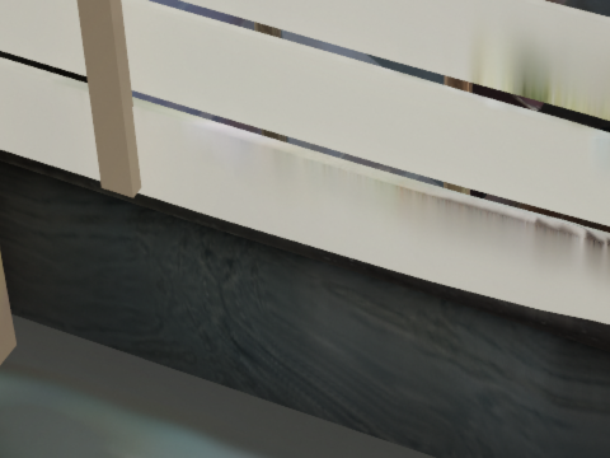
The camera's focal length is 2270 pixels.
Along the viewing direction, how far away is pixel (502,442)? 8.4 ft.
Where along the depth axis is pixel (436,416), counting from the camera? 8.5 ft.
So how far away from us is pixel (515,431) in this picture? 8.4 ft.
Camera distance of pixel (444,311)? 8.1 ft.
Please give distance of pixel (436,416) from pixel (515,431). 0.3 ft.
